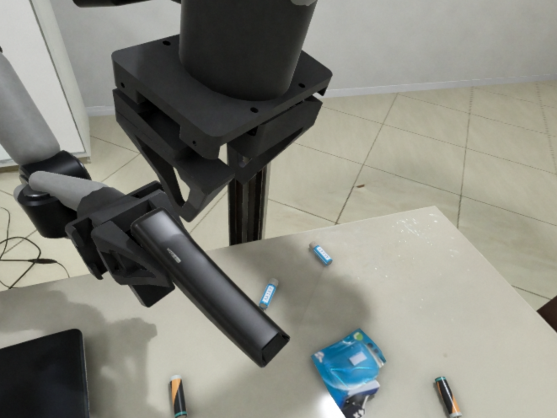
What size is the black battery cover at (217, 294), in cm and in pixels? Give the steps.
Physical size: about 14.8 cm
Opposite edges: (141, 216), (265, 344)
Apparent size = sqrt((265 - 141)^2 + (344 - 216)^2) = 178 px
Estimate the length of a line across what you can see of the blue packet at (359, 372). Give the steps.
Physical size: about 8.6 cm
Opposite edges: (328, 391), (384, 359)
Apparent size = sqrt((384 - 328)^2 + (391 - 359)^2) = 64 px
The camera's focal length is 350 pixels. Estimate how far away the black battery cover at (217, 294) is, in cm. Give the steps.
Distance from the camera = focal length * physical size / apparent size = 350 * 14.8 / 178 = 29.1 cm
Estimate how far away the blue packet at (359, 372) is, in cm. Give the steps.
Distance from the camera = focal length * physical size / apparent size = 350 * 8.6 / 64 = 47.0 cm
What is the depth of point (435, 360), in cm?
48.5
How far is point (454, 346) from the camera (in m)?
0.502
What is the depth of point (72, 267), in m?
1.504
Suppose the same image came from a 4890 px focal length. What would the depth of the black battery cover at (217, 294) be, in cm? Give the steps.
Distance from the camera = focal length * physical size / apparent size = 4890 * 14.8 / 178 = 406.6 cm
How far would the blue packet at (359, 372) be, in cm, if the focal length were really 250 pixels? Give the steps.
Distance from the camera = focal length * physical size / apparent size = 250 * 8.6 / 64 = 33.6 cm
